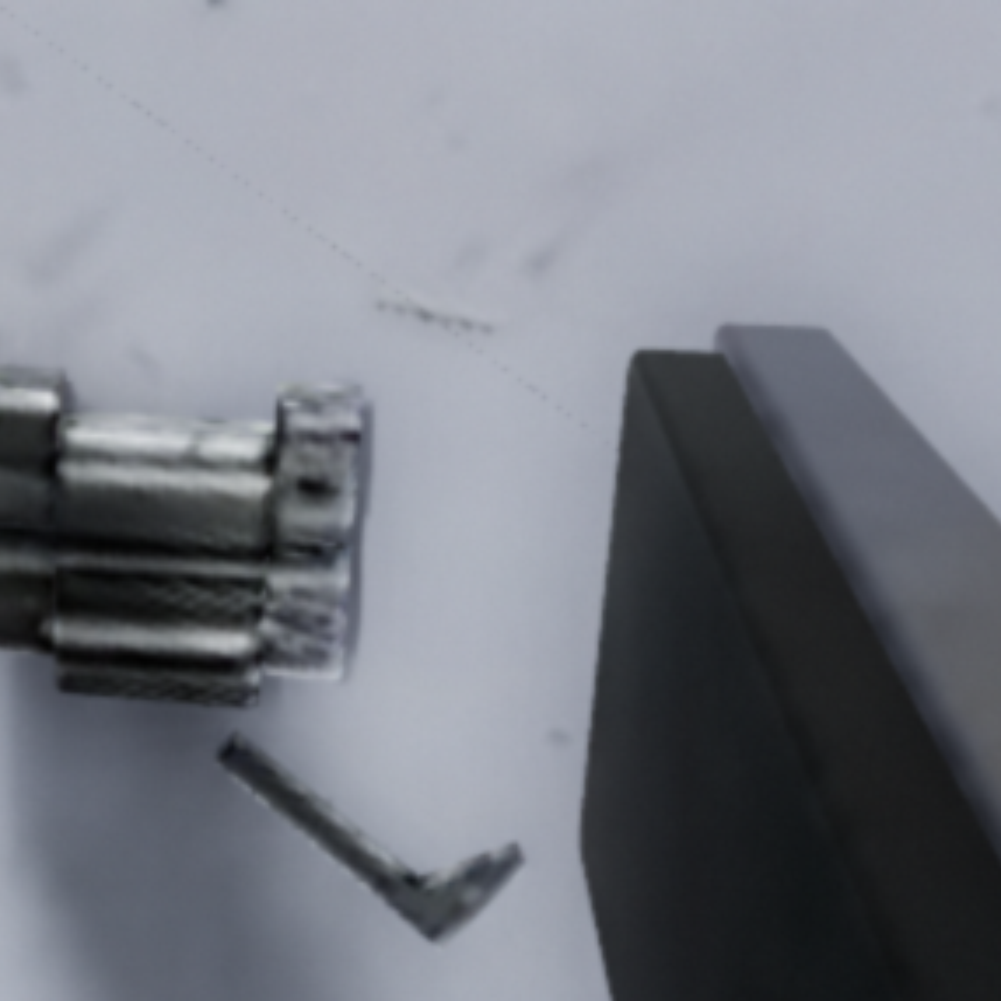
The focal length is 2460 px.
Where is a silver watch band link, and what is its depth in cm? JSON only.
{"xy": [253, 551], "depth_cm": 11.4}
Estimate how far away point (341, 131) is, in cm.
10.9
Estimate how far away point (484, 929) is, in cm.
12.5
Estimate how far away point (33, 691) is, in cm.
12.0
